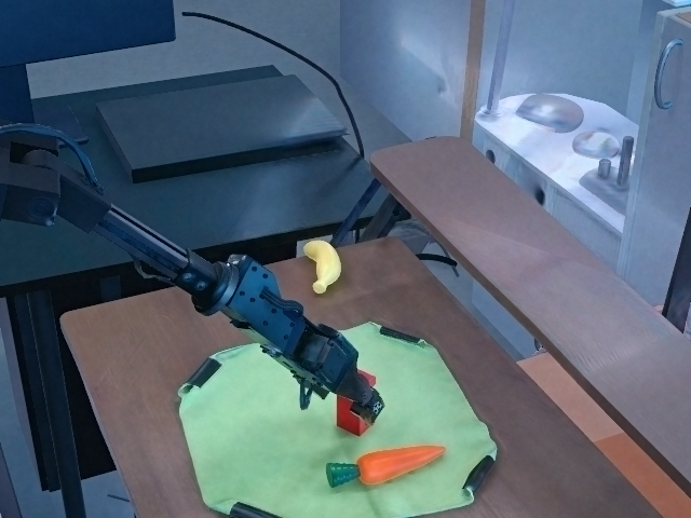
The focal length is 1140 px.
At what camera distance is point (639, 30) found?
2283 mm

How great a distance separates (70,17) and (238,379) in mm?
859

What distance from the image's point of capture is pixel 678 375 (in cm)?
102.4

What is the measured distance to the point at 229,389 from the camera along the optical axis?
3.948ft

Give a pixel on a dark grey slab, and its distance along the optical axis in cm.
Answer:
(141, 145), 181.3 cm

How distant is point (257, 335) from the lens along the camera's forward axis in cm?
96.3

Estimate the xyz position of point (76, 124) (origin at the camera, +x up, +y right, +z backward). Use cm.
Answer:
(22.6, -45.4, -191.6)

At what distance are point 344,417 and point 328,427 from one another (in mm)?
25

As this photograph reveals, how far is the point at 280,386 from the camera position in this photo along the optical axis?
1.21 meters

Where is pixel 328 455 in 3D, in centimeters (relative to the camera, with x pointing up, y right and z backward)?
(-19.3, -1.6, -111.6)

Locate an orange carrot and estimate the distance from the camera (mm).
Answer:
(398, 463), 1080 mm

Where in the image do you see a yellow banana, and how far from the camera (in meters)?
(323, 259), 1.374 meters

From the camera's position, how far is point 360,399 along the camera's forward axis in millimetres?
1052

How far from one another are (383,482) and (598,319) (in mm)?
259

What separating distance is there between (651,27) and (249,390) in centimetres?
139.5

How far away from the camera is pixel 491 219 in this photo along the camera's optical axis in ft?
4.12

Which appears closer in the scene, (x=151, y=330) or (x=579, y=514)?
(x=579, y=514)

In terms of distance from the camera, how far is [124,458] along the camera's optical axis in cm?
111.5

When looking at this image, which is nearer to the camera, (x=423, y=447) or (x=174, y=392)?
(x=423, y=447)
